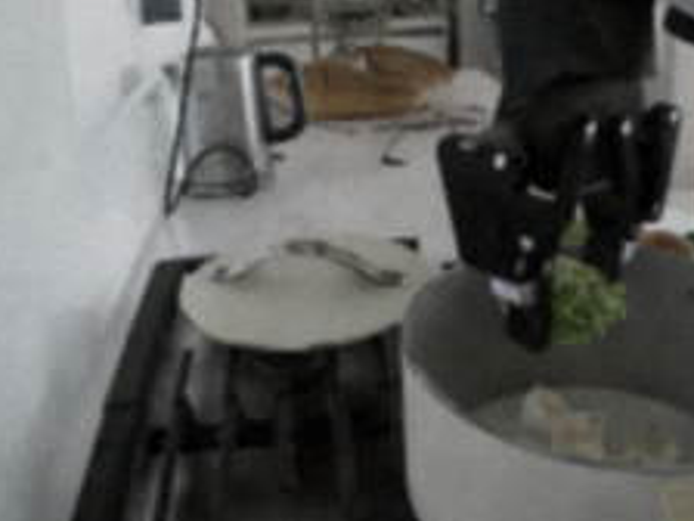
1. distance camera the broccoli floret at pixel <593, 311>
314 millimeters
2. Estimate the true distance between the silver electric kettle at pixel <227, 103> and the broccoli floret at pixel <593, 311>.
729 millimeters
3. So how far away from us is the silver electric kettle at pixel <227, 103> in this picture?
957 millimeters
